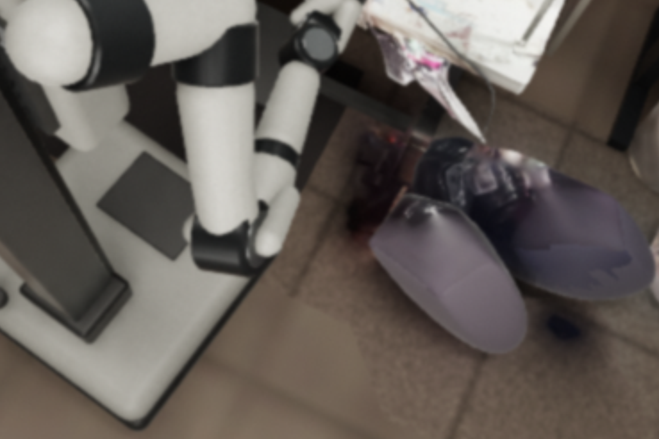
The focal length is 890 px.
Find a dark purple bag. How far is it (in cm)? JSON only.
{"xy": [579, 248], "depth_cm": 177.0}
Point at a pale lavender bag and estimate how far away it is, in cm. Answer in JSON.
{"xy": [443, 272], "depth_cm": 168.6}
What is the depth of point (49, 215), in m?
1.210
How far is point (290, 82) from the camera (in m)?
1.118
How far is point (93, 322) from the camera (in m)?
1.643
